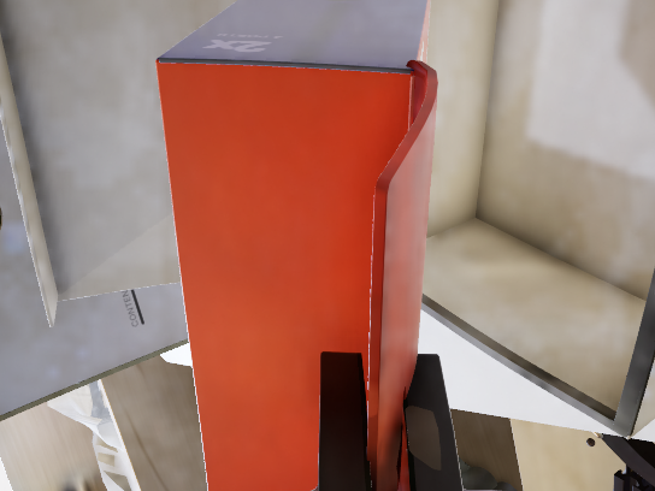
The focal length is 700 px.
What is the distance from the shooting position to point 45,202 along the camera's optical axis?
0.267 m

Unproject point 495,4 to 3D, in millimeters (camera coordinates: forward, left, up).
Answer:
(300, -73, 104)

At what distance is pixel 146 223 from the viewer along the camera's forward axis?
0.283 metres

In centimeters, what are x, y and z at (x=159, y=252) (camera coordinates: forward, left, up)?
(29.2, 7.0, -0.3)

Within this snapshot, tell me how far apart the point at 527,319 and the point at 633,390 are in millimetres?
66

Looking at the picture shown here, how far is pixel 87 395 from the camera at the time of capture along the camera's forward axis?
1.609m

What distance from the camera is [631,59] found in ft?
0.856

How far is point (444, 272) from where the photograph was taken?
1.012 ft

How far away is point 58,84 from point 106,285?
87 mm

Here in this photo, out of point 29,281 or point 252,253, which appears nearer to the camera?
point 252,253

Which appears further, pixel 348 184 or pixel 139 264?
pixel 139 264

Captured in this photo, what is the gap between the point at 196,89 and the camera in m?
0.114

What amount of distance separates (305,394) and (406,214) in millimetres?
67

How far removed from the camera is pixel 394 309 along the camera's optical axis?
0.094m

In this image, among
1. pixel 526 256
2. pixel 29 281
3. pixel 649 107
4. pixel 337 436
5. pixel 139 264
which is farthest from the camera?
pixel 29 281

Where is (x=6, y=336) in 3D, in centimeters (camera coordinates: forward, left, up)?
(42.1, 19.2, -5.4)

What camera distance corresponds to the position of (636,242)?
0.284 m

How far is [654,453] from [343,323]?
1.564 ft

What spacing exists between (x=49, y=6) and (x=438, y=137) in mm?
166

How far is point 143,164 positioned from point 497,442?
1.162m

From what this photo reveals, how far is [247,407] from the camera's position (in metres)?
0.150

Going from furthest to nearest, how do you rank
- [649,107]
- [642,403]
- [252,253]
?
[649,107]
[642,403]
[252,253]
